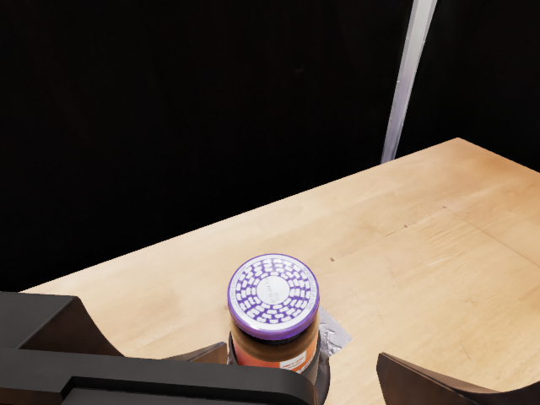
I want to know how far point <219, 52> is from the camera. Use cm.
58.3 centimetres
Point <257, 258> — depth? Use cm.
22.9 centimetres
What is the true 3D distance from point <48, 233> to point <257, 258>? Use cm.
60.5 centimetres
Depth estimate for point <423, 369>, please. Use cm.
10.3 centimetres
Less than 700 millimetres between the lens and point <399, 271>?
Yes
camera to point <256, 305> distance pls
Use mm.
199 millimetres
